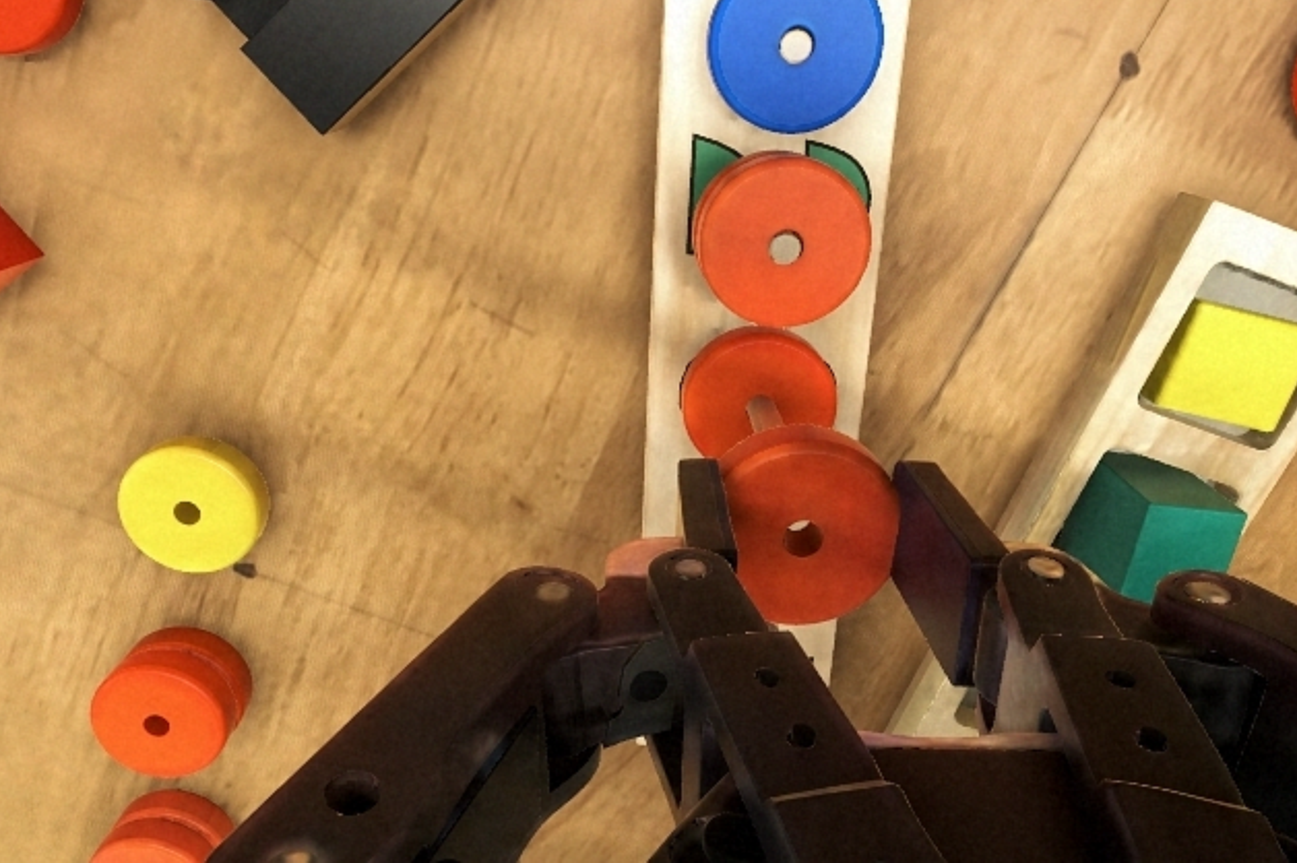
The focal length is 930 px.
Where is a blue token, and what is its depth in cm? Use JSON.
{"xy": [746, 65], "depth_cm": 19.5}
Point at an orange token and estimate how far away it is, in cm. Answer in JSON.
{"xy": [738, 281], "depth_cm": 20.0}
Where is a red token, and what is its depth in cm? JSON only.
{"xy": [184, 719], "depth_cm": 25.2}
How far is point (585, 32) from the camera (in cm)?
21.5
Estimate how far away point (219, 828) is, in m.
0.28
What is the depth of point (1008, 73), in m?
0.22
